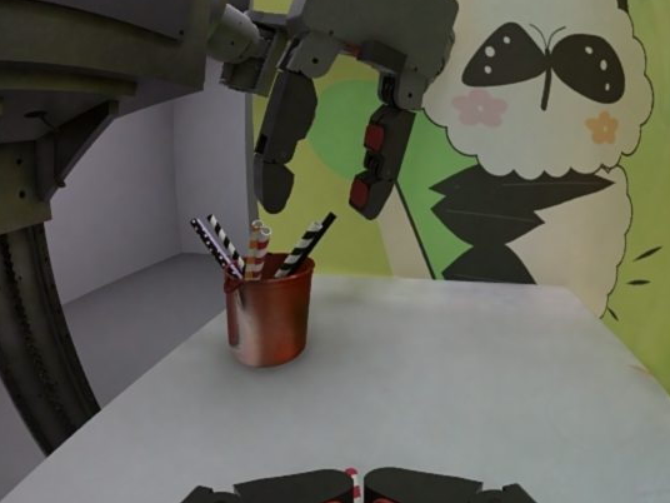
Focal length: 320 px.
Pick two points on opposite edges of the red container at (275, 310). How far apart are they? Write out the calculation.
True size: about 9.0 cm
Endpoints: (226, 307), (308, 312)
Apparent size = sqrt((308 - 226)^2 + (312 - 307)^2) = 82 px
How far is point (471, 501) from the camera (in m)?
0.103
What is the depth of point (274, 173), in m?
0.302
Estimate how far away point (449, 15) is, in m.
0.283
